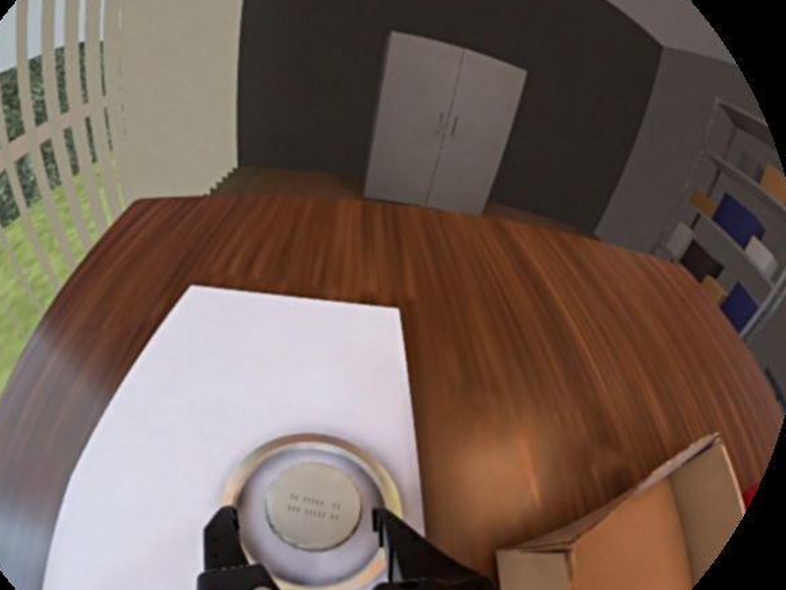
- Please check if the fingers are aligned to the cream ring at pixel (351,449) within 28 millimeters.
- yes
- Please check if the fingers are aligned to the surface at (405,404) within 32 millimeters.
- no
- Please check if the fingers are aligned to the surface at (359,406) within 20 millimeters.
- no
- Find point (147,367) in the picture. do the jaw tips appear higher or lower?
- lower
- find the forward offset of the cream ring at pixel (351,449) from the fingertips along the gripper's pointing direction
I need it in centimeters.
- 4 centimeters
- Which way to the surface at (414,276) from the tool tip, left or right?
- right
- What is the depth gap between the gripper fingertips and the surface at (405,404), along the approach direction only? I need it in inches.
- 3 inches
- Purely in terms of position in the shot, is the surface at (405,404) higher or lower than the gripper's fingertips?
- higher
